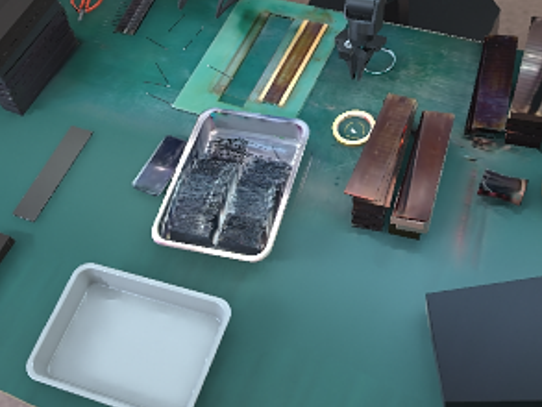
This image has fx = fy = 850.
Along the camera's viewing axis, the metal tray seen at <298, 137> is 1.91 m out.
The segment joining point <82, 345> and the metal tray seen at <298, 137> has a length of 0.65 m.
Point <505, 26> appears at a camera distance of 3.03 m.
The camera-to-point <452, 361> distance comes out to 1.53 m.
